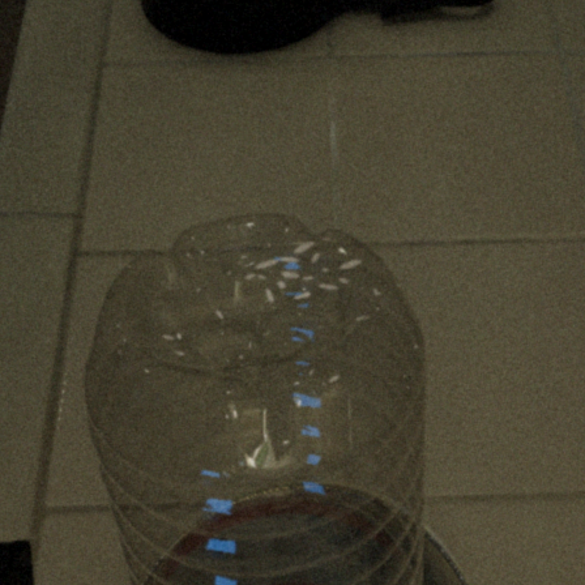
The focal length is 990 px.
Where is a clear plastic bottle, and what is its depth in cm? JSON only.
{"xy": [308, 364], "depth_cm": 15.7}
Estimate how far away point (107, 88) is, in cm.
46.9
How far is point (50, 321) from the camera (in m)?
0.397
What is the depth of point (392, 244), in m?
0.417
